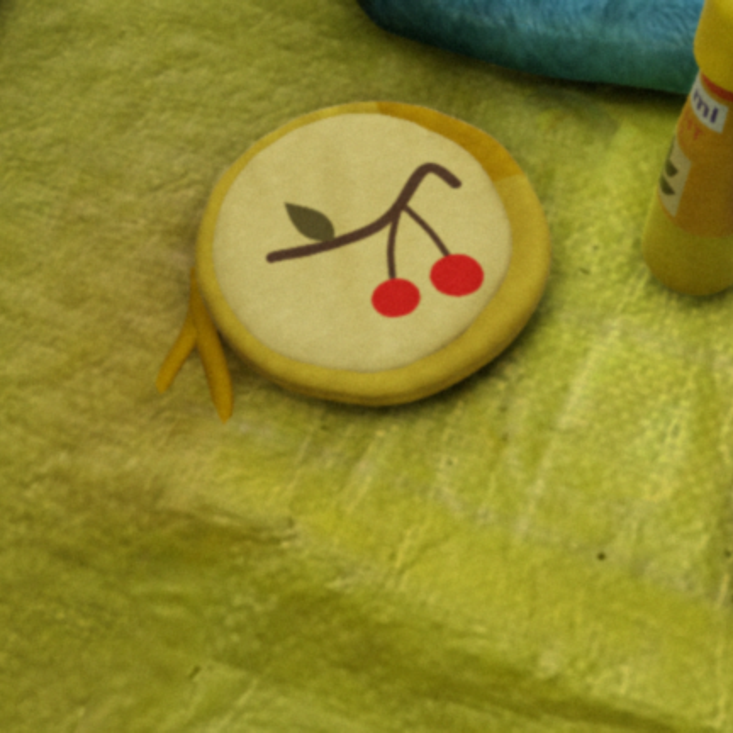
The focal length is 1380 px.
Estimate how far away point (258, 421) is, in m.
0.37
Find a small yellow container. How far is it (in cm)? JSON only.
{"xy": [705, 170], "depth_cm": 34.0}
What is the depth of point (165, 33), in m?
0.43
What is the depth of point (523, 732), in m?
0.33
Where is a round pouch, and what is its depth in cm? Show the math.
Location: (358, 292)
Opposite edges: (188, 274), (549, 234)
Size in the image = sqrt((549 - 188)^2 + (274 - 234)^2) = 363 px
Real size ≈ 9.9 cm
Depth = focal length * real size / size in the image = 1380 * 9.9 / 363 = 37.6 cm
